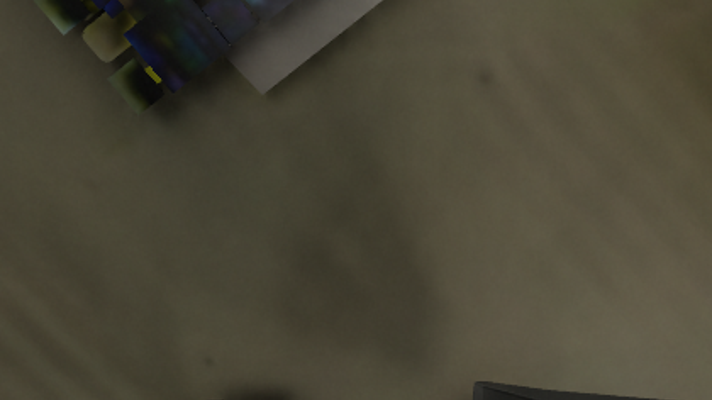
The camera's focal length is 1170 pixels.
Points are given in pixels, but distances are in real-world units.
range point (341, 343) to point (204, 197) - 36 mm
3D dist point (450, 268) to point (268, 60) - 49 mm
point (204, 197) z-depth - 197 mm
